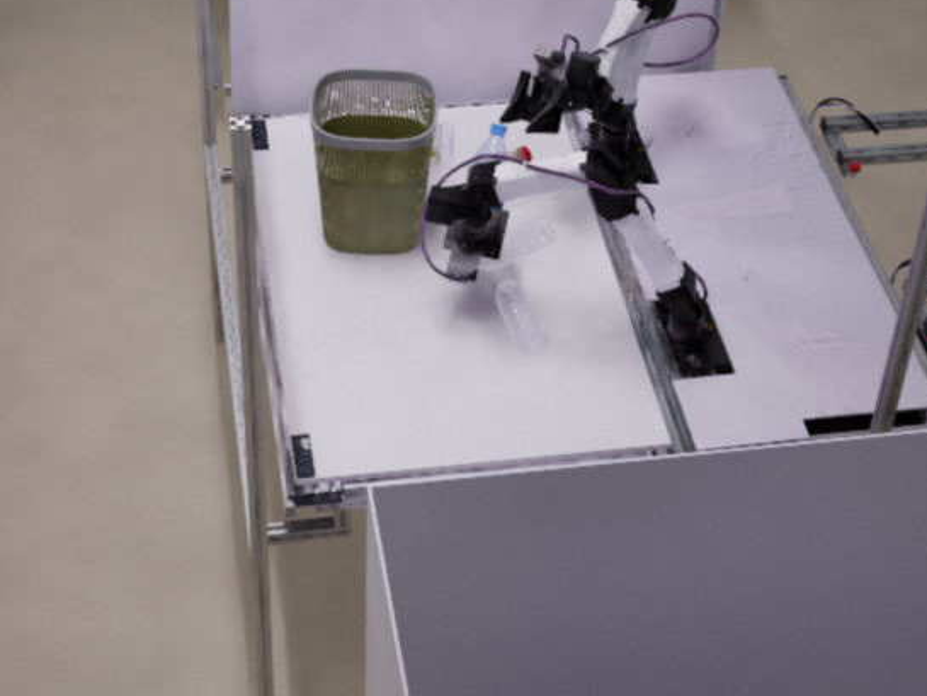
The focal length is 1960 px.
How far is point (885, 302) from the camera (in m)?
3.999
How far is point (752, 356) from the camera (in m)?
3.846
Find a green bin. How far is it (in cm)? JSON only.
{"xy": [358, 194], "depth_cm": 389.6}
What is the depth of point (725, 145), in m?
4.375
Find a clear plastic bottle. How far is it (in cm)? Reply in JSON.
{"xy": [526, 320], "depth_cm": 379.7}
